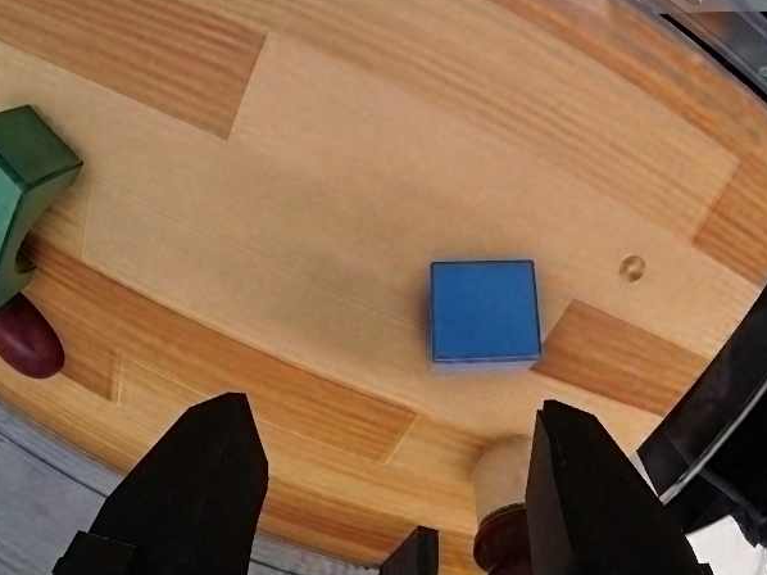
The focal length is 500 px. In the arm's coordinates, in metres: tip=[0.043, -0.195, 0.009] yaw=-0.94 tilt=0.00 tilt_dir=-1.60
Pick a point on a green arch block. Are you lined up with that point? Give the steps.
Green arch block: pixel (19, 153)
Spot straight below the gripper: (404, 290)
Offset right in the picture ≈ -0.104 m
Offset up in the picture ≈ 0.050 m
Picture right, in the arm's axes = (cos(yaw), sin(yaw)) = (cos(-0.94), sin(-0.94)) = (0.590, -0.808)
Picture up, in the arm's axes = (-sin(yaw), cos(yaw)) = (0.808, 0.590)
Move = offset right × picture right + offset up × picture up = -0.104 × (0.590, -0.808) + 0.050 × (0.808, 0.590) = (-0.021, 0.114) m
Target = tip + move = (0.043, -0.195) + (-0.021, 0.114) = (0.022, -0.081) m
Length of the move = √((-0.021)² + 0.114²) = 0.116 m
Lined up (within 0.02 m)? 0.116 ≥ 0.02, so no
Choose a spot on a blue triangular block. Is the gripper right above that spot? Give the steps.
Blue triangular block: pixel (470, 336)
Spot straight below the gripper: (404, 290)
Offset right in the picture ≈ 0.018 m
Offset up in the picture ≈ -0.004 m
Picture right, in the arm's axes = (cos(yaw), sin(yaw)) = (cos(-0.94), sin(-0.94)) = (0.590, -0.808)
Picture up, in the arm's axes = (-sin(yaw), cos(yaw)) = (0.808, 0.590)
Move = offset right × picture right + offset up × picture up = 0.018 × (0.590, -0.808) + (-0.004) × (0.808, 0.590) = (0.007, -0.017) m
Target = tip + move = (0.043, -0.195) + (0.007, -0.017) = (0.050, -0.212) m
Length of the move = √(0.007² + (-0.017)²) = 0.018 m
Lined up (within 0.02 m)? 0.018 < 0.02, so yes
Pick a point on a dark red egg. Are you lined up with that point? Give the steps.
Dark red egg: pixel (14, 345)
Spot straight below the gripper: (404, 290)
Offset right in the picture ≈ -0.144 m
Offset up in the picture ≈ -0.021 m
Picture right, in the arm's axes = (cos(yaw), sin(yaw)) = (cos(-0.94), sin(-0.94)) = (0.590, -0.808)
Picture up, in the arm's axes = (-sin(yaw), cos(yaw)) = (0.808, 0.590)
Move = offset right × picture right + offset up × picture up = -0.144 × (0.590, -0.808) + (-0.021) × (0.808, 0.590) = (-0.102, 0.104) m
Target = tip + move = (0.043, -0.195) + (-0.102, 0.104) = (-0.059, -0.091) m
Length of the move = √((-0.102)² + 0.104²) = 0.146 m
Lined up (within 0.02 m)? 0.146 ≥ 0.02, so no
